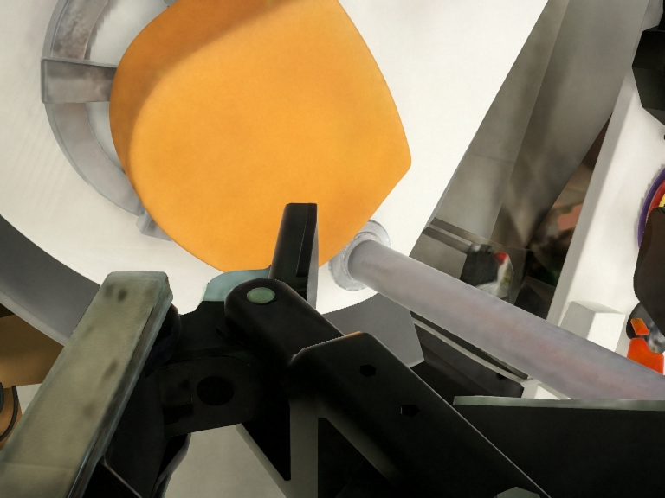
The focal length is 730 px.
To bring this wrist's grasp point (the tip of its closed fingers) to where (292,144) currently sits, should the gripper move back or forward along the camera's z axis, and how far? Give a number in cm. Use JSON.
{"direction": "forward", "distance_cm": 12.0}

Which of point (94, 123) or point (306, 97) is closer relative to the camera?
point (306, 97)

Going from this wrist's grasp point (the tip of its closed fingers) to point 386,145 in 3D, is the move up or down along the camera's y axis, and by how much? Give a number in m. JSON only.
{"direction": "up", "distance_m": 0.038}

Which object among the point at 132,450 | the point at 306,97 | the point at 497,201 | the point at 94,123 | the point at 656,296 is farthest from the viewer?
the point at 497,201

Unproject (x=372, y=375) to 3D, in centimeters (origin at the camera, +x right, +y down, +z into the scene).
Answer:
(0.5, 1.6, 9.3)

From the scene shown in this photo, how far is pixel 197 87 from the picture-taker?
0.26 metres

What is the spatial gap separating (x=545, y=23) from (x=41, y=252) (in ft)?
4.95

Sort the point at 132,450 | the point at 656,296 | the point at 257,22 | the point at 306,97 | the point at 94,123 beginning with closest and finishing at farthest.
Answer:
the point at 132,450 < the point at 656,296 < the point at 257,22 < the point at 306,97 < the point at 94,123

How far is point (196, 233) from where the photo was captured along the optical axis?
0.950ft

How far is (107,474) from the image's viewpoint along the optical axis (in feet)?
0.27

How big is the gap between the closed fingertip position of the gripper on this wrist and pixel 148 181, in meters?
0.14

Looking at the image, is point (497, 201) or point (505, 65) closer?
point (505, 65)

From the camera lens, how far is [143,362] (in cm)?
10.1

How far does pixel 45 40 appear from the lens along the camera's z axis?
0.29m

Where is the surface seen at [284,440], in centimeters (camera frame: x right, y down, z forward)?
(-0.8, 3.2, 12.1)

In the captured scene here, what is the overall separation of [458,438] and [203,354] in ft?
0.15

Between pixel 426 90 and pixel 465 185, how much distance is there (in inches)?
53.23

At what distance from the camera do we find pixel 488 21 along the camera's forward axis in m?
0.43

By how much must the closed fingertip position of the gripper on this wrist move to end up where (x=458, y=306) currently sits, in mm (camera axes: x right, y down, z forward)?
(27, 33, 176)

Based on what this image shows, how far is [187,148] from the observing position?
10.66 inches

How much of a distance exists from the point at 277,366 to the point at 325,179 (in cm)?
20.6

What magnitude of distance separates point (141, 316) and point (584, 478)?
6.3 centimetres

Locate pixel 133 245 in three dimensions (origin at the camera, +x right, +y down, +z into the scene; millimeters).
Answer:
(-94, -1, 345)

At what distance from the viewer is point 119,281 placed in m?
0.11

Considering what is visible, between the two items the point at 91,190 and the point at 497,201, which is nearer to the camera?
the point at 91,190

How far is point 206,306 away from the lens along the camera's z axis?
126mm
